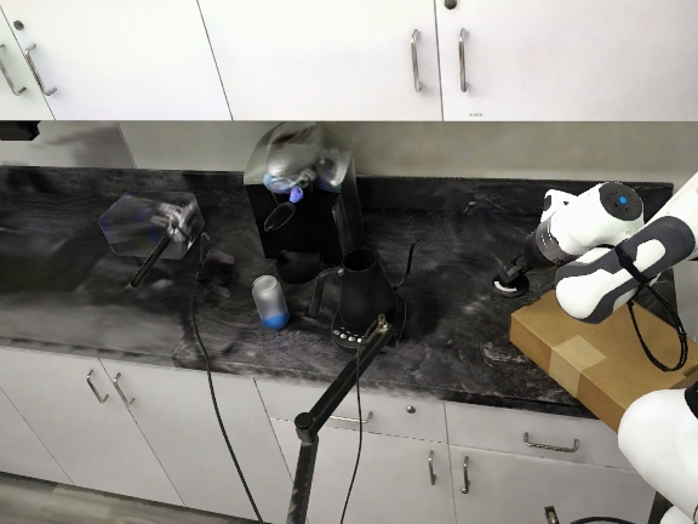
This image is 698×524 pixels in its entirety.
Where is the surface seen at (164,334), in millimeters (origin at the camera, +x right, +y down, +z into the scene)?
(-448, 175, 1645)

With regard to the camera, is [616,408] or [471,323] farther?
[471,323]

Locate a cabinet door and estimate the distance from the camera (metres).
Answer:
[107, 455], 2.057 metres

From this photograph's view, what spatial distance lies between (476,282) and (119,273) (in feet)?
3.156

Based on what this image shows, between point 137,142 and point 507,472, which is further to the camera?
point 137,142

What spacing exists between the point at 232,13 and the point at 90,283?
2.968 feet

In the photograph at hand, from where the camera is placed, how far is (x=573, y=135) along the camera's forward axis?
1617 mm

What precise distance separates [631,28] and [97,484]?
6.668 ft

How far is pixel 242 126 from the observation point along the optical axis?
186.3 centimetres

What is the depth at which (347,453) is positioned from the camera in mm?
1679

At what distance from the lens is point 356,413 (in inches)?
61.09

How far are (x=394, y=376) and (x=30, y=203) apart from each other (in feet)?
4.718

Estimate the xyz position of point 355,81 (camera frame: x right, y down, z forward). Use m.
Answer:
(0.013, -0.347, 1.310)

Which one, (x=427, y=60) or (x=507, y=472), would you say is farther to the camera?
(x=507, y=472)

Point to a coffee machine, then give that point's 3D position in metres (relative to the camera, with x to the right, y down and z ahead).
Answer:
[312, 214], at (-0.090, -0.117, 1.654)

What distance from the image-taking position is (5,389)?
194.7 centimetres

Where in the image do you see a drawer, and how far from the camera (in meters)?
(421, 422), 1.510 meters

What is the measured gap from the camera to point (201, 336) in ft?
5.311

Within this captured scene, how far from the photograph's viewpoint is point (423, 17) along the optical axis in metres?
1.190

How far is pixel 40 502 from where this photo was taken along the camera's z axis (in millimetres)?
2362
